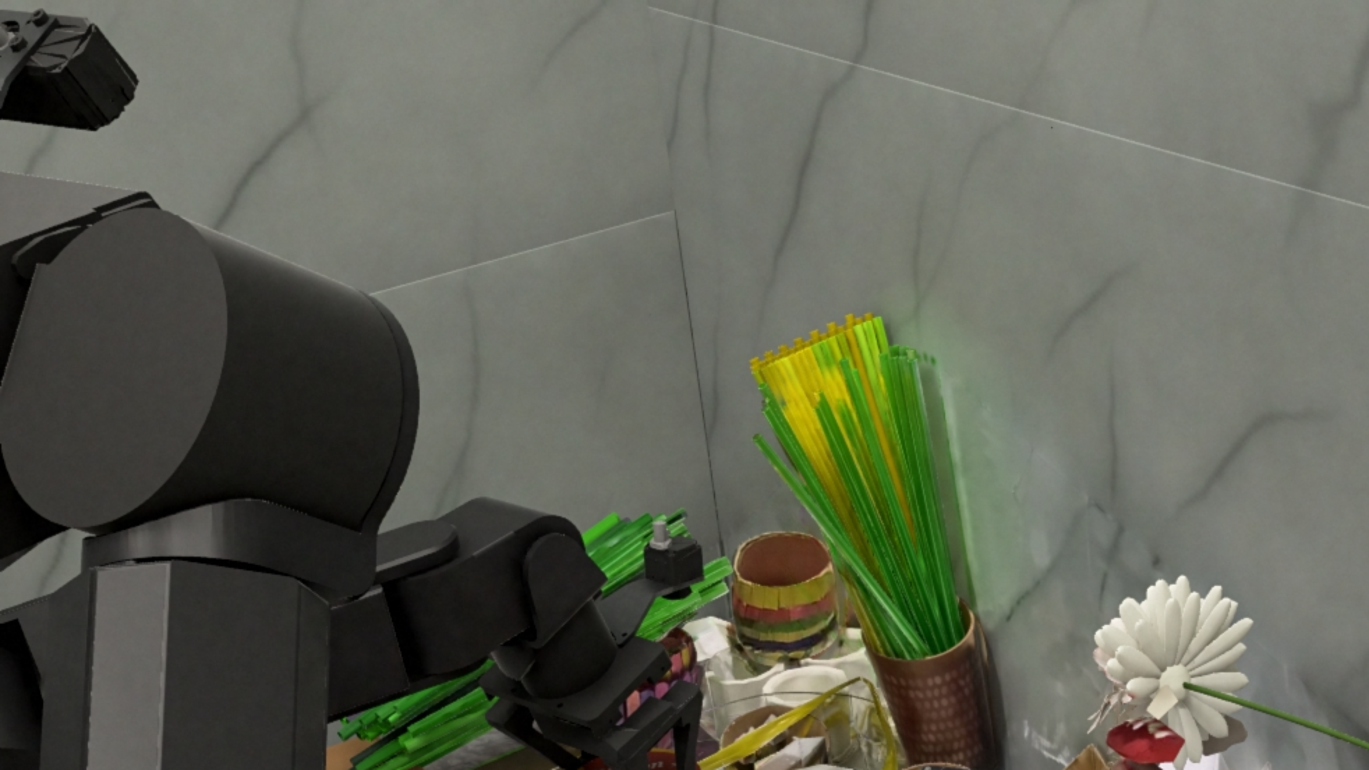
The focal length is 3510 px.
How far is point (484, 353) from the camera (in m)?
2.320
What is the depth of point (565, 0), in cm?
228.6
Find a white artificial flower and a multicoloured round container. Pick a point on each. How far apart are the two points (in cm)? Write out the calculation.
White artificial flower: pixel (1171, 649), depth ≈ 176.0 cm
Multicoloured round container: pixel (781, 628), depth ≈ 226.3 cm
Difference in the image plane ≈ 21.1 cm
Depth difference = 226.3 − 176.0 = 50.3 cm
Distance = √(difference in the image plane² + depth difference²) = √(21.1² + 50.3²) = 54.5 cm
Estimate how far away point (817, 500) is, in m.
2.072
